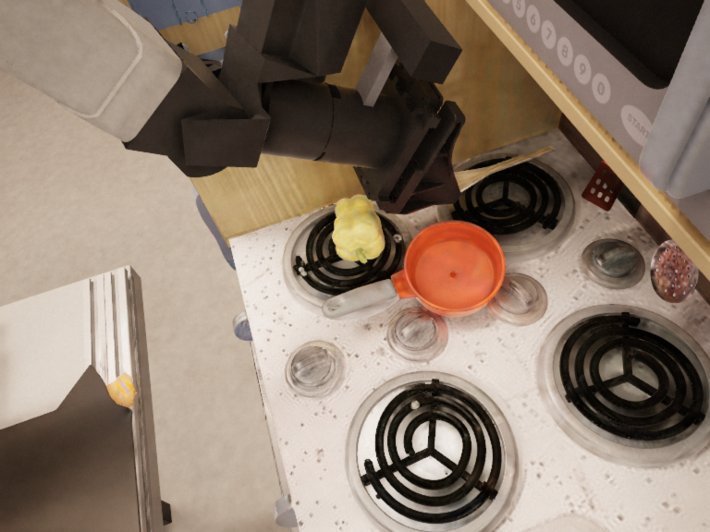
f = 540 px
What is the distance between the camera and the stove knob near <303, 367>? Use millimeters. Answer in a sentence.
The image puts the stove knob near <303, 367> at a depth of 458 millimetres.
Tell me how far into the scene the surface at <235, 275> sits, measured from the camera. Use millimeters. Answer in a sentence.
The z-distance from the camera to the surface at <235, 275> is 1303 millimetres.
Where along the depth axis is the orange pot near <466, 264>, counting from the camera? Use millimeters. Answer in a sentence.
The orange pot near <466, 264> is at a depth of 503 millimetres.
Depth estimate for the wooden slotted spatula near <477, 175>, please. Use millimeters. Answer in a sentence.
The z-distance from the camera to the wooden slotted spatula near <477, 175> is 507 millimetres.
